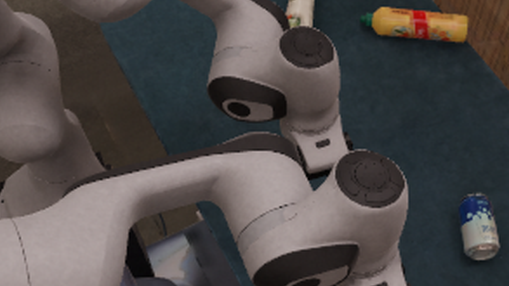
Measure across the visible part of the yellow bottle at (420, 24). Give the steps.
Physical size ~ 20.9 cm
Edge pixels: (372, 19), (467, 29)
Size in pixels = sqrt((467 - 372)**2 + (29 - 19)**2) = 96 px
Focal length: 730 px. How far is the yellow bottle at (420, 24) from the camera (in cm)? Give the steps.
Distance = focal length * physical size / size in pixels = 730 * 20.9 / 96 = 158.9 cm
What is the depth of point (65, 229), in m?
0.602
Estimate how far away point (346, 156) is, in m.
0.713
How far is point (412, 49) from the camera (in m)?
1.630
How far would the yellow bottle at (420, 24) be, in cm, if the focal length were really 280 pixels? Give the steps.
Distance = focal length * physical size / size in pixels = 280 * 20.9 / 96 = 61.0 cm
